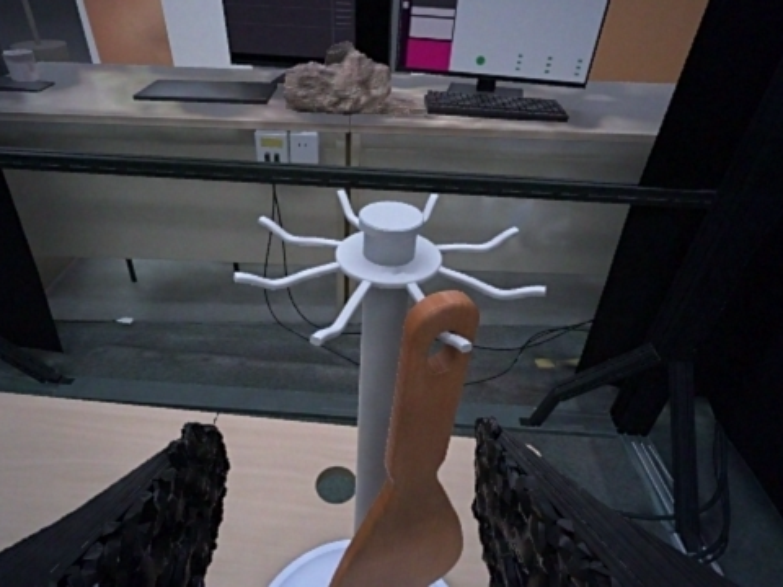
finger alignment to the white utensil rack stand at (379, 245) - 10 millimeters to the right, 8 millimeters up.
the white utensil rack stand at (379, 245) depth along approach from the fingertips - 95 millimeters.
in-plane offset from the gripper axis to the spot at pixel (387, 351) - 14 millimeters to the right, 43 millimeters down.
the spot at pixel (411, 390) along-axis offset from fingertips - 65 millimeters.
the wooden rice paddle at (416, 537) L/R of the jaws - Right.
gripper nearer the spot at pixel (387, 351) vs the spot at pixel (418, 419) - The spot at pixel (418, 419).
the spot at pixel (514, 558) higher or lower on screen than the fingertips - Lower.
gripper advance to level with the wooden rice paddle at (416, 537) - 90 millimeters.
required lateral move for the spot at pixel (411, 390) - Right.
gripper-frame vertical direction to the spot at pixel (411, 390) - Down.
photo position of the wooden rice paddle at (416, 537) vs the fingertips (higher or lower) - Lower.
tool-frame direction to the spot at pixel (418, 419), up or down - Down.
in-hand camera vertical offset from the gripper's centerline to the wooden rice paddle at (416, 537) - 141 millimeters down.
